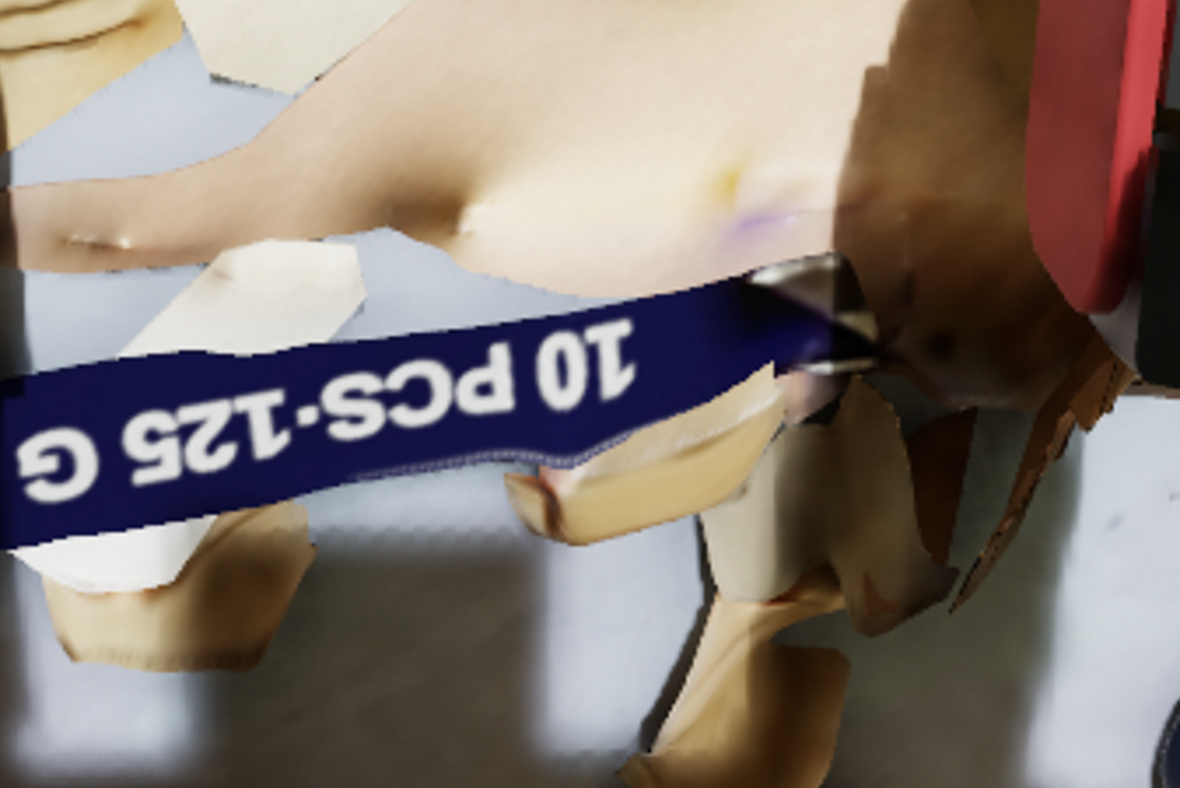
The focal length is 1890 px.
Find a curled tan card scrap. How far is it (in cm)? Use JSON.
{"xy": [660, 478], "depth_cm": 22.1}
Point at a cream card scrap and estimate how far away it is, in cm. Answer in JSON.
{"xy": [306, 1], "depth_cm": 19.4}
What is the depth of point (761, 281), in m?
0.22
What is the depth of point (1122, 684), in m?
0.28
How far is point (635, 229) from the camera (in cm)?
21.8
